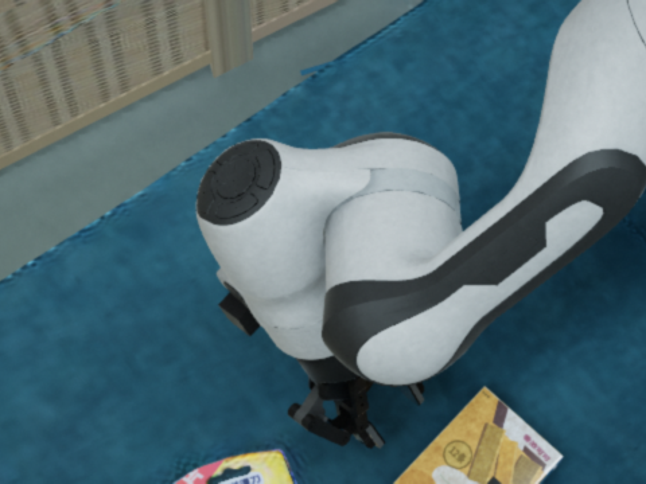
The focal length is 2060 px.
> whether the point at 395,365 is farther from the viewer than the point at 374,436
no
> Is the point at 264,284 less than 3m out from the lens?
yes
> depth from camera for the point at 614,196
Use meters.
The camera is 1.29m from the point at 614,196.
